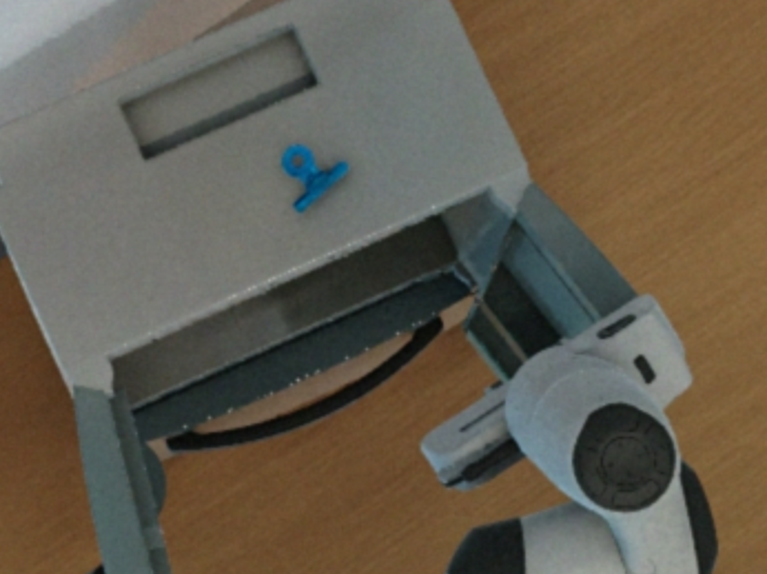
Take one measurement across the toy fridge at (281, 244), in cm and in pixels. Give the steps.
Actual size ≈ 38.5 cm
Endpoints: (66, 381), (498, 106)
Size in pixels = sqrt((498 - 66)^2 + (381 - 106)^2) = 512 px
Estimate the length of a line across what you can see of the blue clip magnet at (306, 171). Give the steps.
Actual size ≈ 4.4 cm
Endpoints: (286, 148), (324, 190)
Size in pixels = sqrt((324 - 286)^2 + (190 - 148)^2) = 57 px
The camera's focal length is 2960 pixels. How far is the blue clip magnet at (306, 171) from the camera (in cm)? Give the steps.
Distance from the camera = focal length * actual size / size in pixels = 2960 * 4.4 / 57 = 228.5 cm
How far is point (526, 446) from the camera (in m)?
2.041
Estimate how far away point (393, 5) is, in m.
2.238
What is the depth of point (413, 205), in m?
2.219
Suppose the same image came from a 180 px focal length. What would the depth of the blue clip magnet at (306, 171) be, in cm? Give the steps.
Distance from the camera = focal length * actual size / size in pixels = 180 * 4.4 / 57 = 13.9 cm
